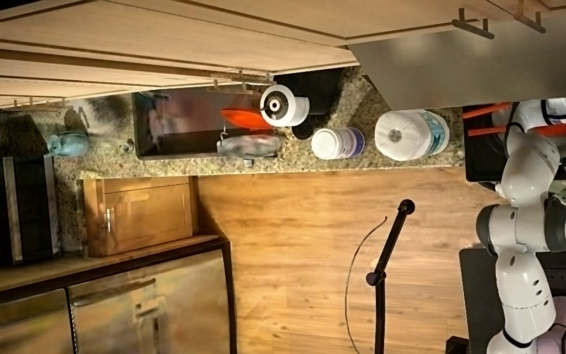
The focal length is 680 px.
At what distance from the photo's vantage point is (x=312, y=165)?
256.5 cm

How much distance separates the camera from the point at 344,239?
3471 mm

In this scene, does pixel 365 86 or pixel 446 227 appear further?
pixel 446 227

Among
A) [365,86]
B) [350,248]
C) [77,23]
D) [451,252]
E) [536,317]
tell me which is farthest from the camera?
[350,248]

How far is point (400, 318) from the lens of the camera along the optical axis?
334.0cm

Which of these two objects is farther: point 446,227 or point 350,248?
point 350,248

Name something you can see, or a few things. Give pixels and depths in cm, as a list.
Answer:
- red utensil (468, 115): 210.1 cm

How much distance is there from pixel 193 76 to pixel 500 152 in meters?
1.028

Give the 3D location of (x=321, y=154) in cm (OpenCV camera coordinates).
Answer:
(13.0, -7.6, 229.8)

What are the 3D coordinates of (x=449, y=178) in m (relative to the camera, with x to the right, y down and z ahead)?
(0.775, 0.006, 3.162)

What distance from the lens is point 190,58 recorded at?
151.9 cm

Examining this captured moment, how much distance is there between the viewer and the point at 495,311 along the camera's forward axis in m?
2.061

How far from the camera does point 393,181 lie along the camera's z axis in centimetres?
330.9

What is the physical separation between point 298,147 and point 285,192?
1063 mm

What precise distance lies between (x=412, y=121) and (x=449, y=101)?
2.128 ft

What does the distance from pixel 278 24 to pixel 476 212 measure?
2212 mm

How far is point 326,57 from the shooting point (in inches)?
64.66

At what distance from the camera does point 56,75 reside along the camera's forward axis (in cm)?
164.6
